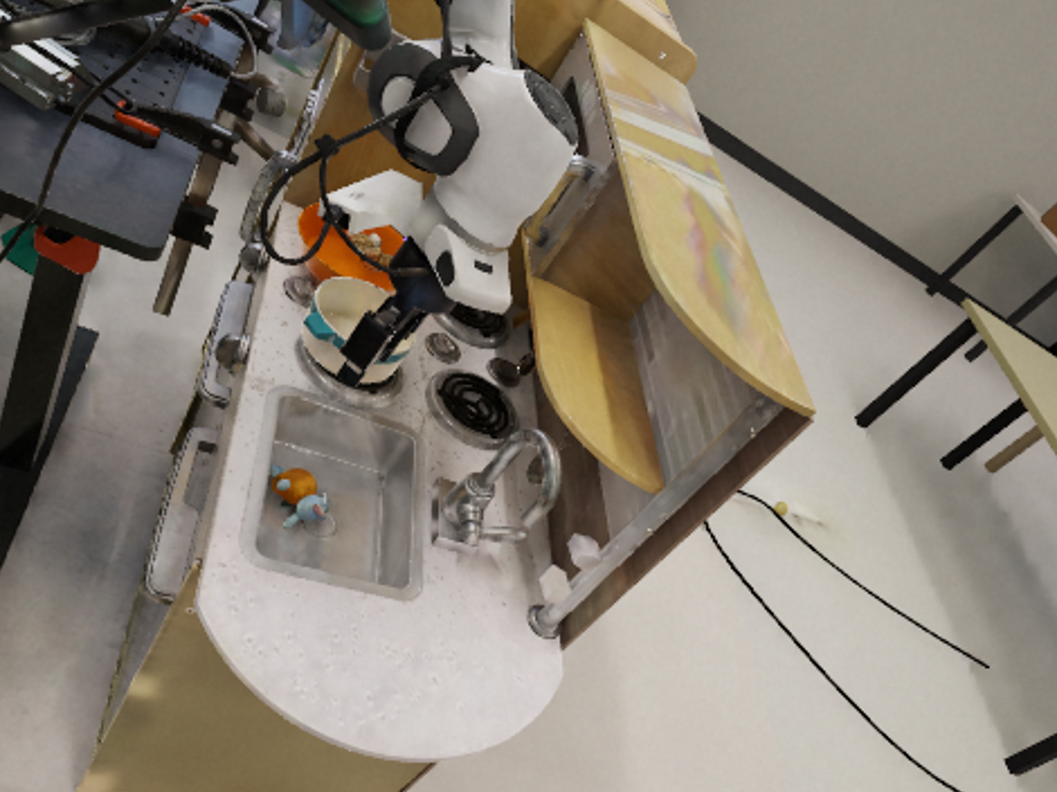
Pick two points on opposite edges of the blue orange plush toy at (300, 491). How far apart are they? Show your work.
Actual span: about 6.1 cm
Opposite edges: (296, 468), (306, 521)
Apparent span = sqrt((306 - 296)^2 + (521 - 468)^2) = 54 px
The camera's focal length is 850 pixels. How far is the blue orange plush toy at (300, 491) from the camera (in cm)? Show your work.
Distance = focal length * actual span / apparent span = 850 * 6.1 / 54 = 96.0 cm
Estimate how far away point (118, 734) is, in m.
0.99
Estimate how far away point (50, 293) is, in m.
1.04
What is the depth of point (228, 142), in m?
0.84
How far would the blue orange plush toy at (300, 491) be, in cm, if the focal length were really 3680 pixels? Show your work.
Distance = focal length * actual span / apparent span = 3680 * 6.1 / 54 = 415.7 cm
